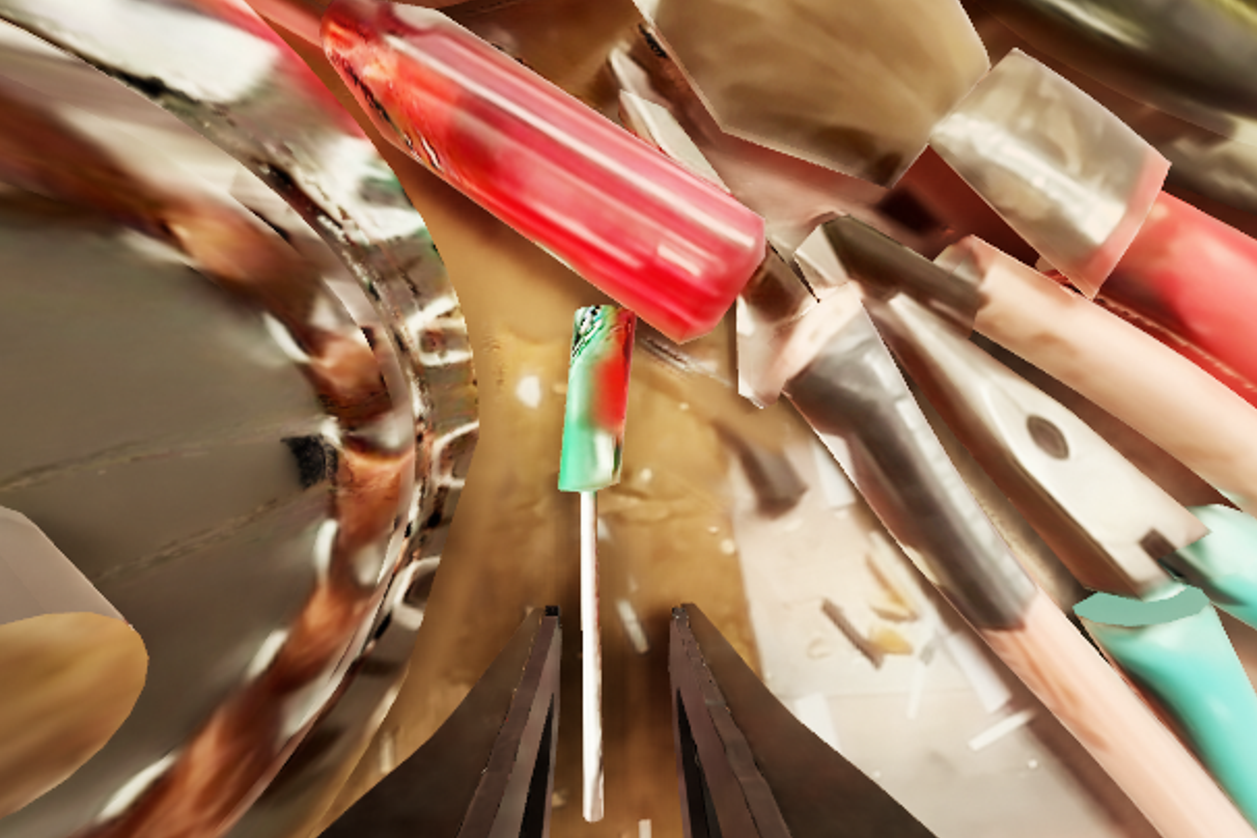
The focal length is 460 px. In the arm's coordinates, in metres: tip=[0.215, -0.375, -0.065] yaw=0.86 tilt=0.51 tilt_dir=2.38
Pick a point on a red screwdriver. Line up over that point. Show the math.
Red screwdriver: pixel (654, 252)
Going straight down, the gripper lands at: (614, 625)
Error right in the picture ≈ 0.007 m
Error up in the picture ≈ 0.069 m
Picture right, in the arm's axes = (cos(yaw), sin(yaw)) = (cos(0.86), sin(0.86)) = (0.652, 0.758)
Picture up, in the arm's axes = (-sin(yaw), cos(yaw)) = (-0.758, 0.652)
Move = error right × picture right + error up × picture up = 0.007 × (0.652, 0.758) + 0.069 × (-0.758, 0.652) = (-0.048, 0.050) m
New position = tip + move = (0.215, -0.375) + (-0.048, 0.050) = (0.167, -0.325) m
Distance to move = √((-0.048)² + 0.050²) = 0.069 m
Lined up before moving (within 0.02 m)? 0.069 ≥ 0.02, so no
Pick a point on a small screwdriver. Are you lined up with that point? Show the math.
Small screwdriver: pixel (583, 451)
Going straight down, the gripper lands at: (614, 625)
Error right in the picture ≈ -0.006 m
Error up in the picture ≈ 0.034 m
Picture right, in the arm's axes = (cos(yaw), sin(yaw)) = (cos(0.86), sin(0.86)) = (0.652, 0.758)
Picture up, in the arm's axes = (-sin(yaw), cos(yaw)) = (-0.758, 0.652)
Move = error right × picture right + error up × picture up = -0.006 × (0.652, 0.758) + 0.034 × (-0.758, 0.652) = (-0.030, 0.018) m
New position = tip + move = (0.215, -0.375) + (-0.030, 0.018) = (0.185, -0.357) m
Distance to move = √((-0.030)² + 0.018²) = 0.035 m
Lined up (within 0.02 m)? 0.035 ≥ 0.02, so no
